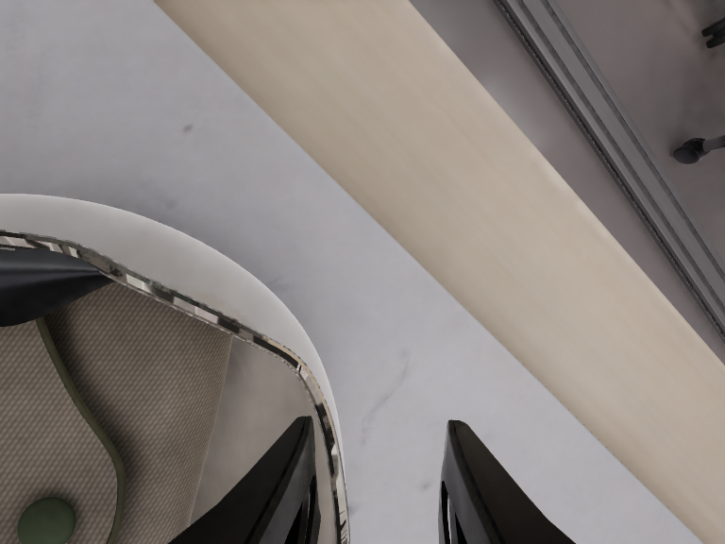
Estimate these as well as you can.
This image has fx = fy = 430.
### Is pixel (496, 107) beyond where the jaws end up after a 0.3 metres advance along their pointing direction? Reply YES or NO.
NO

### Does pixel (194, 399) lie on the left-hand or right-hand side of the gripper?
left

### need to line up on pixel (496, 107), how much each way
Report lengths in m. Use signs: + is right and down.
[0.050, -0.062]

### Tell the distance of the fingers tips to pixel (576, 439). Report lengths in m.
0.139

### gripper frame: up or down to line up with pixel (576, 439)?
down

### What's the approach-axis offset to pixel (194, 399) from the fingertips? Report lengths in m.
0.020

